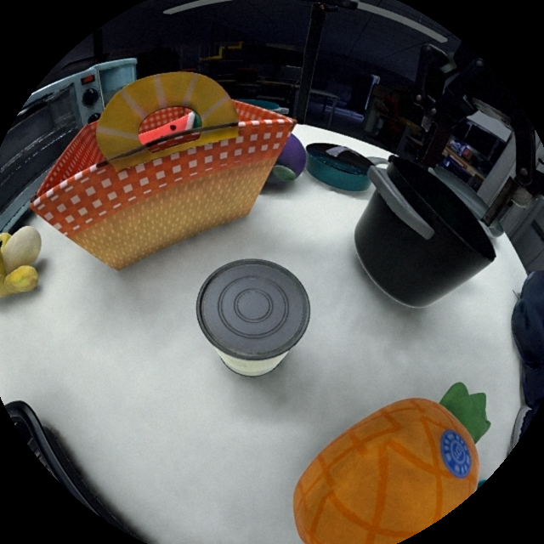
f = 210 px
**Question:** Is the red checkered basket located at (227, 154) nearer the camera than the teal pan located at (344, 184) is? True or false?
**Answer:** True

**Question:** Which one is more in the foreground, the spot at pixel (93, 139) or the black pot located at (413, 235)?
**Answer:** black pot located at (413, 235)

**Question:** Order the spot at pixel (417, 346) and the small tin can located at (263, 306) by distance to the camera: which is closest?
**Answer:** small tin can located at (263, 306)

